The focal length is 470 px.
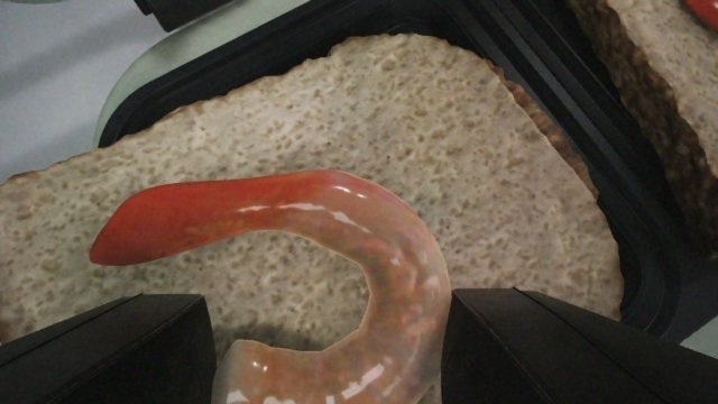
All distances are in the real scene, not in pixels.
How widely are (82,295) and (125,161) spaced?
0.032 meters

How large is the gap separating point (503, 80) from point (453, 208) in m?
0.038

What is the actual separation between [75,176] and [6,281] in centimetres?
2.6

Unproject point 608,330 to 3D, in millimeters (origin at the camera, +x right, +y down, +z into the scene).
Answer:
(25, 13, 47)

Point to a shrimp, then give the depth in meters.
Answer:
(364, 228), 0.061 meters

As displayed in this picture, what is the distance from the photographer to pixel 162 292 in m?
0.101

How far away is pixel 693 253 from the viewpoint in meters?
0.122

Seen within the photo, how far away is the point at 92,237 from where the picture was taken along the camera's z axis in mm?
103

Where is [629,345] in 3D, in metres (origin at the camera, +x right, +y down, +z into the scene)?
(0.025, 0.013, 0.043)

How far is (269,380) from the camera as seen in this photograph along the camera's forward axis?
0.065 meters

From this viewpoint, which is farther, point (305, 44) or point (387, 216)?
point (305, 44)

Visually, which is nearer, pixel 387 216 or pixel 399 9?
pixel 387 216

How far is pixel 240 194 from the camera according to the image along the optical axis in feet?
0.201

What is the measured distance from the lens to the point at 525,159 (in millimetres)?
114

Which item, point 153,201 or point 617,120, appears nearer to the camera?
point 153,201

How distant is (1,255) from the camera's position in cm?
10.1

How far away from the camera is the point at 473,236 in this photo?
10.8 centimetres

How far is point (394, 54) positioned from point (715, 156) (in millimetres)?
82
